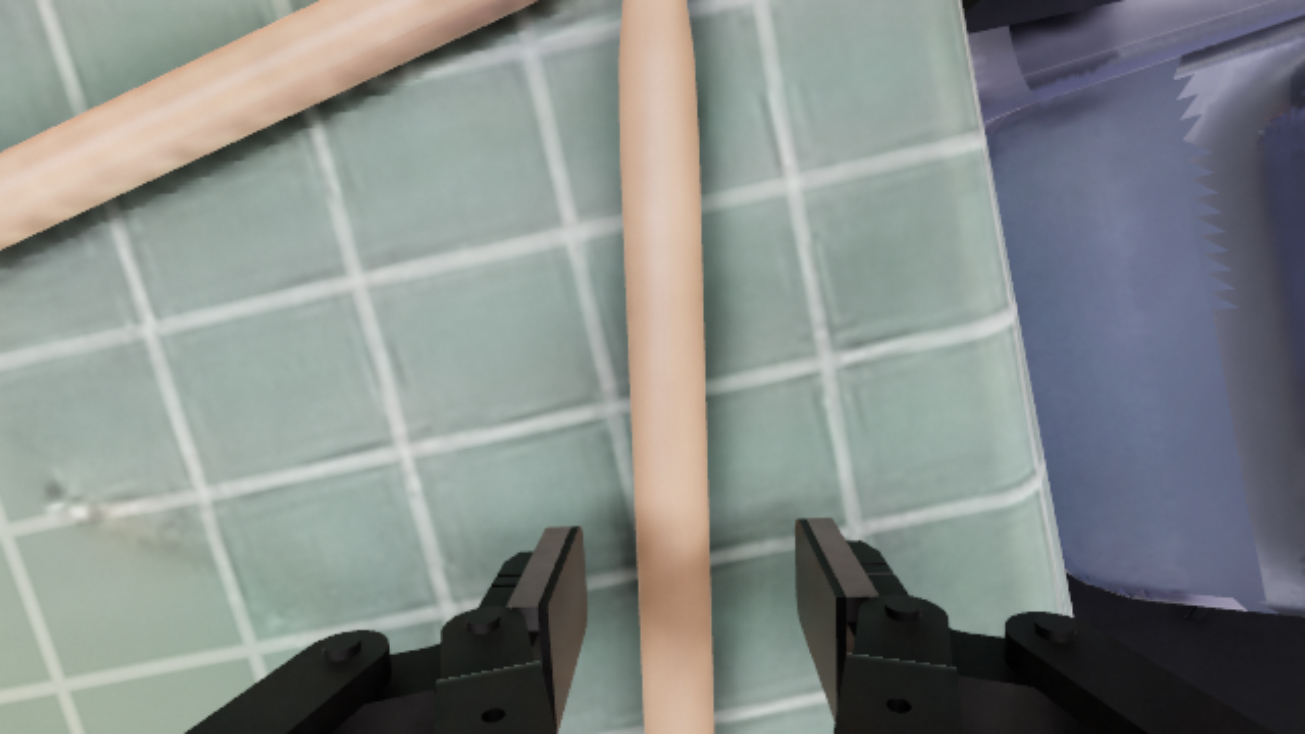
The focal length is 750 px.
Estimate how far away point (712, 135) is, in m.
0.158
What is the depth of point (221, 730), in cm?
8.7
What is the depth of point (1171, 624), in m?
0.434
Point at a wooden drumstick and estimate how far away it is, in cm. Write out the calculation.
Pixel: (665, 404)
Endpoints: (630, 368), (705, 365)
Size in pixels = sqrt((705 - 630)**2 + (368 - 365)**2) = 75 px
Physical size ~ 1.5 cm
Depth = focal length * physical size / size in pixels = 750 * 1.5 / 75 = 15.0 cm
